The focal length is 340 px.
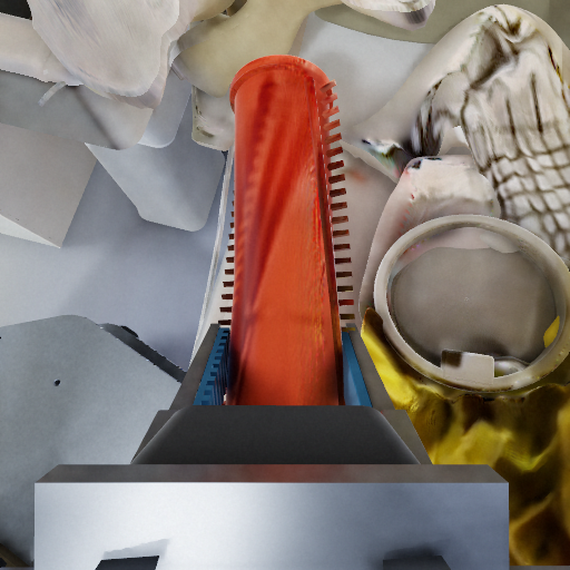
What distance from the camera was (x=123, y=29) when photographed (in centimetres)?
16.5

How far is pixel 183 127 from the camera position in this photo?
80.7 cm

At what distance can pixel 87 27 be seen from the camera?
164 mm

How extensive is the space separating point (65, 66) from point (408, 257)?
0.21 m

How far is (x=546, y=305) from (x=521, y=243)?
1.37 inches

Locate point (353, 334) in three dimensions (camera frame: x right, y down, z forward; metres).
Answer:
(0.024, 0.018, 0.121)

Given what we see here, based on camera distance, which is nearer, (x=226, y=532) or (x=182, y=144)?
(x=226, y=532)

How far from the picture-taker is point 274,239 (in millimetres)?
113

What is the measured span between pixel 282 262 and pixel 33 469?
0.70 meters

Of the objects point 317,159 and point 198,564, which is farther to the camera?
point 317,159

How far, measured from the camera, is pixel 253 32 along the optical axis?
18.3 cm

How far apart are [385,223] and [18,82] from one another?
218 mm

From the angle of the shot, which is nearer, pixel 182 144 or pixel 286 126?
pixel 286 126

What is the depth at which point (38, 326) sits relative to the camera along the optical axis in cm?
62.3

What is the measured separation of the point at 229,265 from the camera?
0.690 ft

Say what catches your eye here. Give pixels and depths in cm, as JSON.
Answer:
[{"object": "round lid", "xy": [495, 303], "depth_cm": 17.9}, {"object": "red-orange brush", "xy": [275, 110], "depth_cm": 12.0}]

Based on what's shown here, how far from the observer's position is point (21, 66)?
0.18 metres

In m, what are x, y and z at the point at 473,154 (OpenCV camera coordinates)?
(0.106, -0.074, 0.191)
